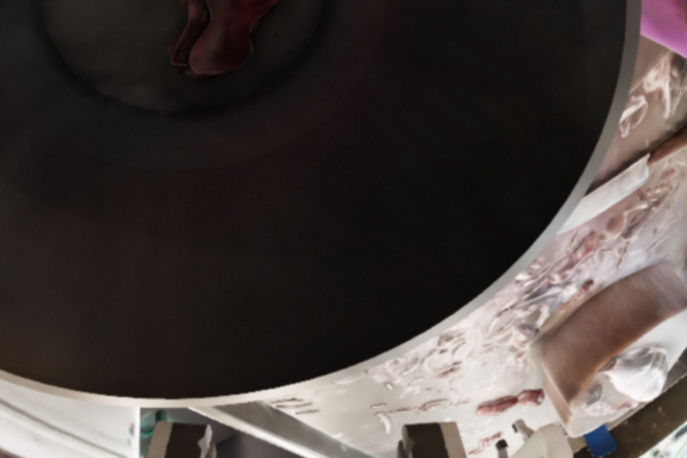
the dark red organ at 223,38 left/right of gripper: Left.
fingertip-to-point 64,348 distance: 9.9cm.
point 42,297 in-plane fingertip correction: 10.7cm to the left, then 1.0cm up.
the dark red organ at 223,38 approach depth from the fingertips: 21.1cm.
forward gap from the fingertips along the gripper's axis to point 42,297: 5.2cm.
